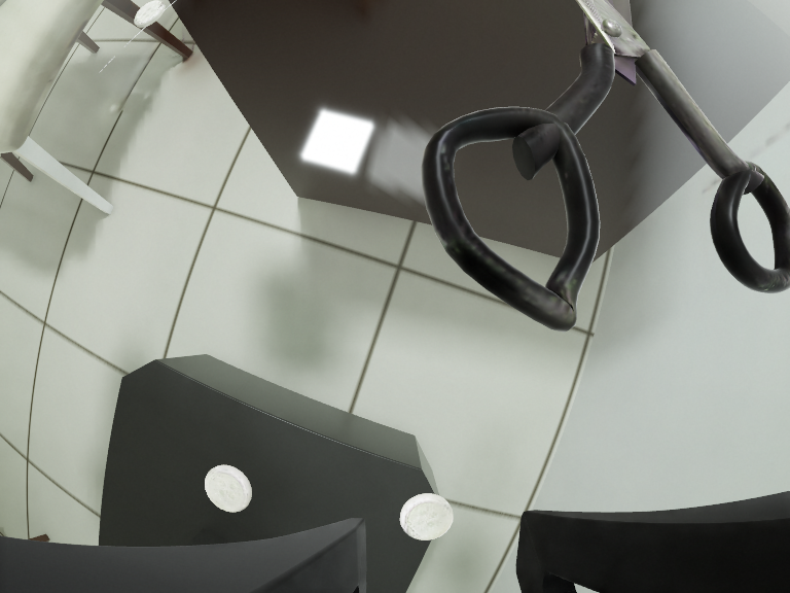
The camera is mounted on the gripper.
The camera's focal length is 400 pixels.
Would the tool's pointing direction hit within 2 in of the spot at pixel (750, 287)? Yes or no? no
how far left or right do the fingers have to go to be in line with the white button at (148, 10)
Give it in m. 0.088 m to the left.
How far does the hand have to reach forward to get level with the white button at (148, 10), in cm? 0.9 cm forward.
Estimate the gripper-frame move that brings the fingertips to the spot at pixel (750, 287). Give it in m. Go 0.086 m to the right, 0.050 m up and 0.008 m forward.
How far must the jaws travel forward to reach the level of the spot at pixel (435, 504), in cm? Roughly 1.0 cm ahead of the tips.
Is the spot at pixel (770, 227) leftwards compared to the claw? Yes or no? no
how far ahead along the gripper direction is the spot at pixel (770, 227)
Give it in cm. 1.1 cm or so.
